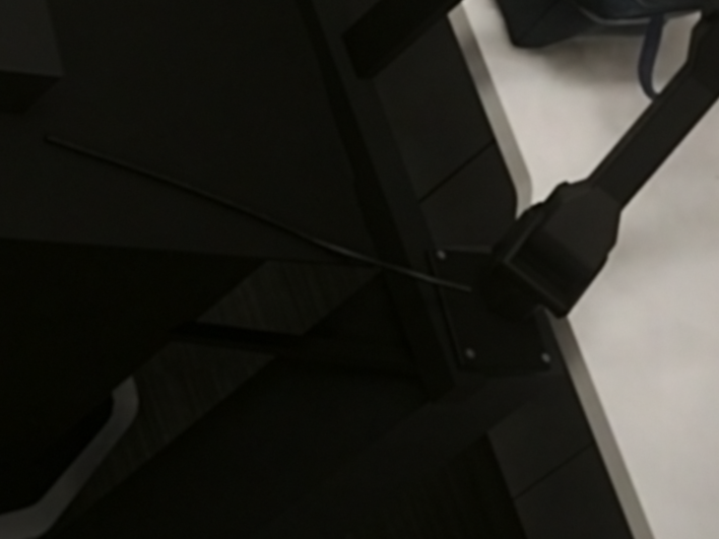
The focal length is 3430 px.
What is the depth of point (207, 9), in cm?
328.1
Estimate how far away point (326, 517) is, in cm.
344.6
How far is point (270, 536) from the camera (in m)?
3.440
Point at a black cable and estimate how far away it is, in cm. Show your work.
Pixel: (348, 253)
Edge pixels: (45, 135), (422, 280)
Span in pixels = sqrt((422 - 45)^2 + (280 - 135)^2) = 404 px
Actual span: about 38.4 cm
Depth = focal length * actual span / span in pixels = 3430 * 38.4 / 404 = 326.0 cm
